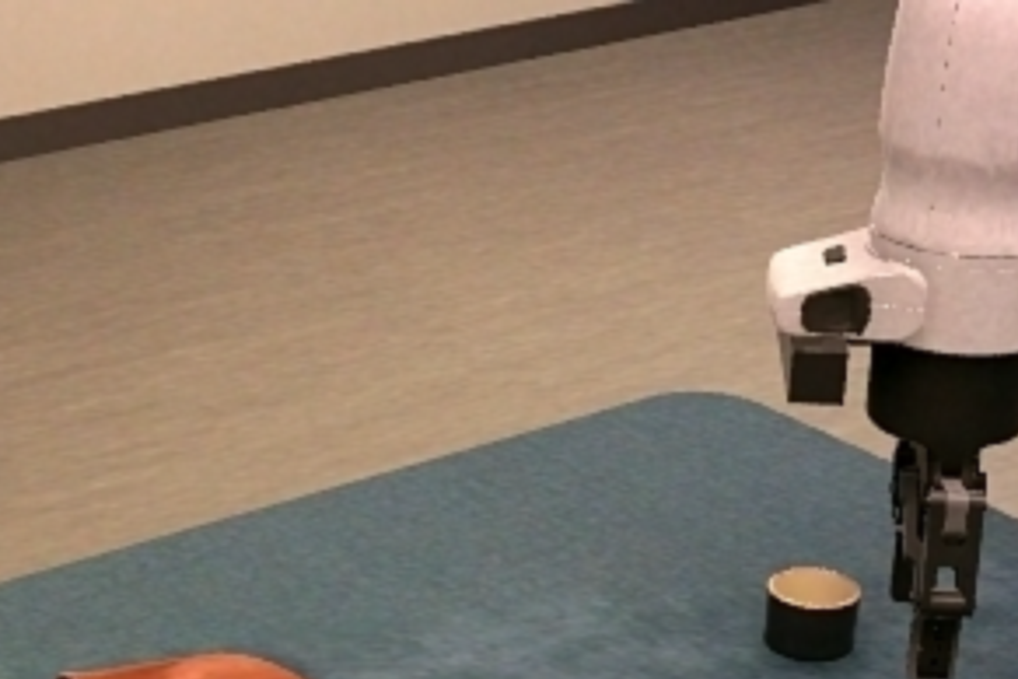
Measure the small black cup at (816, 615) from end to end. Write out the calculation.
Physical size ≈ 5.4 cm
Opposite edges: (766, 611), (856, 619)
Size in pixels = √((856 − 766)² + (619 − 611)²) = 90 px
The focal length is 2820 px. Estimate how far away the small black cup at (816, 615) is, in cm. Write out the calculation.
Depth = focal length × physical size ÷ size in pixels = 2820 × 5.4 ÷ 90 = 169.2 cm
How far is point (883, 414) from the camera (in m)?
1.303
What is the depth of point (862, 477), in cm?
199.3
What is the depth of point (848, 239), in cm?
130.8
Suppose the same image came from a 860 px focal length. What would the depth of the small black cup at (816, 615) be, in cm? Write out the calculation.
Depth = focal length × physical size ÷ size in pixels = 860 × 5.4 ÷ 90 = 51.6 cm
